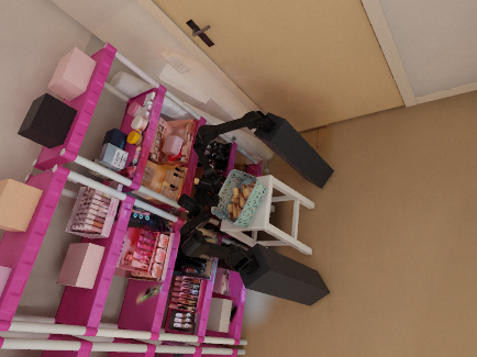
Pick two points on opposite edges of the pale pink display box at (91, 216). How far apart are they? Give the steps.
Actual size ≈ 19.9 cm
Edge pixels: (85, 237), (99, 195)
Size in pixels = √((99 - 85)² + (237 - 195)²) = 44 px
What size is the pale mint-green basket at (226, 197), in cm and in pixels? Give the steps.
Actual size ≈ 27.8 cm
Edge pixels: (227, 222), (251, 174)
Size in pixels = √((251 - 227)² + (222 - 174)²) = 54 px
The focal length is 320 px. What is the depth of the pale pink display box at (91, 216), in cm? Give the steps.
Depth = focal length × actual size / size in pixels = 320 × 19.9 / 44 = 144.7 cm
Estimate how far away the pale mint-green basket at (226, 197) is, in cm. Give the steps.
Depth = focal length × actual size / size in pixels = 320 × 27.8 / 54 = 164.7 cm
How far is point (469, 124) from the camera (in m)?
1.695
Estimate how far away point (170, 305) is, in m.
1.729
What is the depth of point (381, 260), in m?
1.689
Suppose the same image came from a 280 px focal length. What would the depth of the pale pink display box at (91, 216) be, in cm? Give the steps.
Depth = focal length × actual size / size in pixels = 280 × 19.9 / 44 = 126.6 cm
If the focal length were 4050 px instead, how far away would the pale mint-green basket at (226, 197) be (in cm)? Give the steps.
Depth = focal length × actual size / size in pixels = 4050 × 27.8 / 54 = 2085.0 cm
